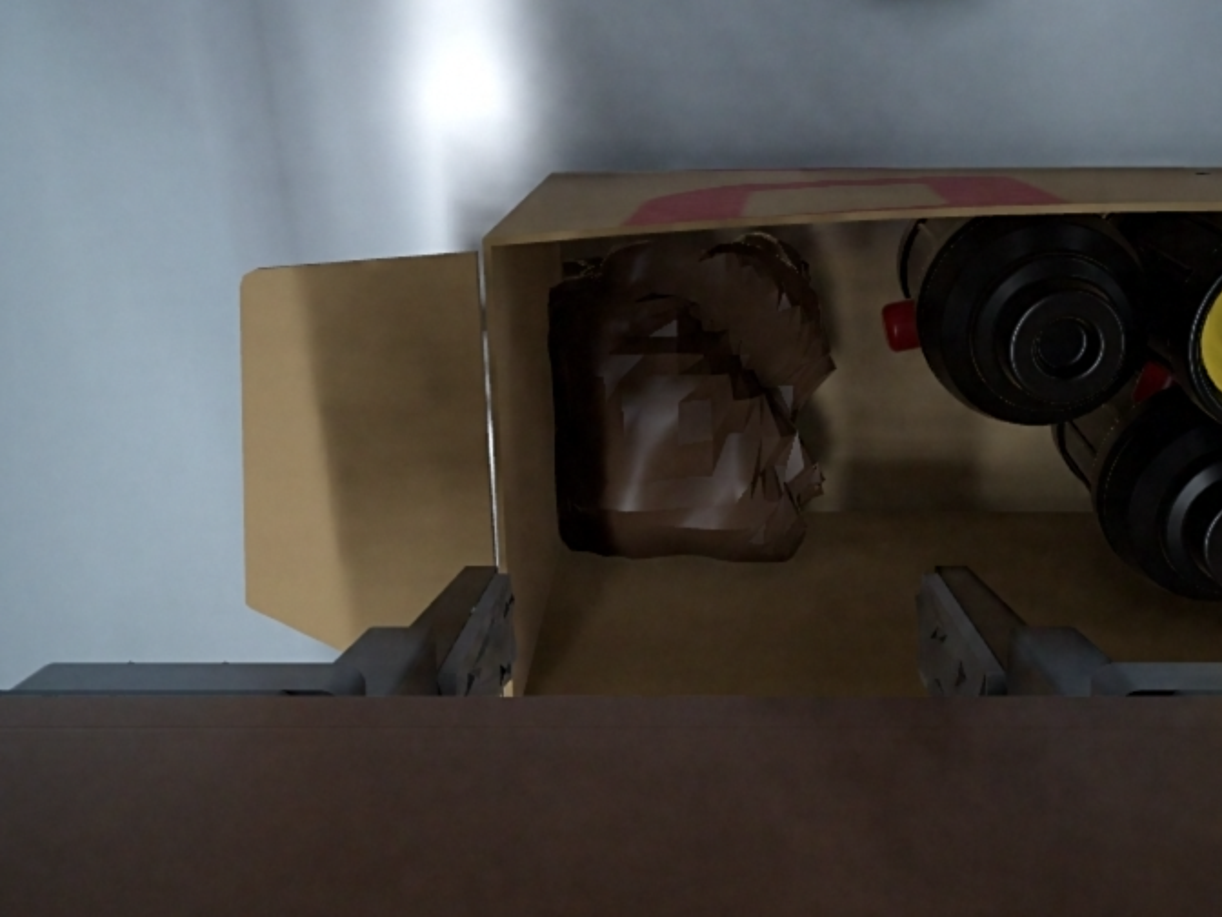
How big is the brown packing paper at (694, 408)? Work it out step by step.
True span ≈ 6.4 cm
Opposite edges: (686, 246), (702, 556)
Apparent span = √((702 − 686)² + (556 − 246)²) = 310 px
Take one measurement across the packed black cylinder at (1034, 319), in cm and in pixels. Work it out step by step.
True span ≈ 4.6 cm
Opposite edges: (882, 319), (1152, 319)
Apparent span = 1152 − 882 = 270 px
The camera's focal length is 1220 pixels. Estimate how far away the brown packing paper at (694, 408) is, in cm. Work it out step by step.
Distance = focal length × true span / apparent span = 1220 × 6.4 / 310 = 25.2 cm
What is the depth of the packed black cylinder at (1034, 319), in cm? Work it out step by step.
Distance = focal length × true span / apparent span = 1220 × 4.6 / 270 = 20.8 cm
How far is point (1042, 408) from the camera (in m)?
0.204
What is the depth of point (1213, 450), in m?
0.210
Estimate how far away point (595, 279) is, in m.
0.239
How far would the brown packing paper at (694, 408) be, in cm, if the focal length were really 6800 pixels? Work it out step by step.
Distance = focal length × true span / apparent span = 6800 × 6.4 / 310 = 140.4 cm
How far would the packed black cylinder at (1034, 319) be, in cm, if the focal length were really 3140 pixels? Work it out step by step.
Distance = focal length × true span / apparent span = 3140 × 4.6 / 270 = 53.5 cm
